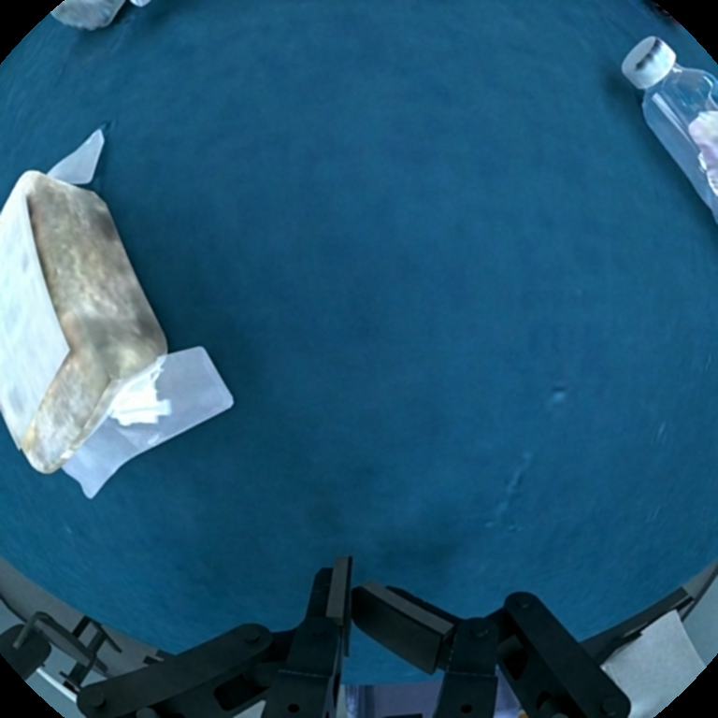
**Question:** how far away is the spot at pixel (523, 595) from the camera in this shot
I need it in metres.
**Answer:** 0.071

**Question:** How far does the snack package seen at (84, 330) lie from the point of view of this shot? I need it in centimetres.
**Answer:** 7.0

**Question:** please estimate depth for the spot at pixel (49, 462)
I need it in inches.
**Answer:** 2.9

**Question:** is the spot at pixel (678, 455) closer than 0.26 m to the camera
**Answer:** Yes

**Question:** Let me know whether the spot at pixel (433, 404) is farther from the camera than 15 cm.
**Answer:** No

